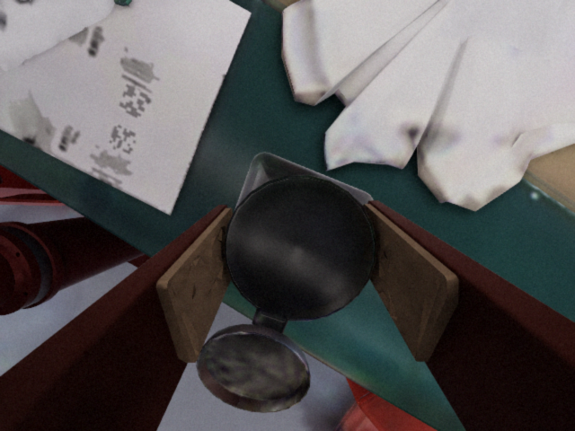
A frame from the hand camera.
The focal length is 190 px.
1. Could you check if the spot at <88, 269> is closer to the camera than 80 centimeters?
yes
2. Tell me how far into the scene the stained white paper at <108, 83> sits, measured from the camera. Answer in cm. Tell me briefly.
About 17.1 centimeters from the camera.
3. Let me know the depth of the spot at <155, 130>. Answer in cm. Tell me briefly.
The camera is 17.5 centimeters from the spot at <155, 130>.
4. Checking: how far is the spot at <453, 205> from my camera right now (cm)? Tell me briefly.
Maybe 17.7 centimeters.
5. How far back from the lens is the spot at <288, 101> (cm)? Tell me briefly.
Depth: 17.0 centimeters.
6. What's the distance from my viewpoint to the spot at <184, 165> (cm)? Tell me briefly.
17.8 centimeters from the camera.
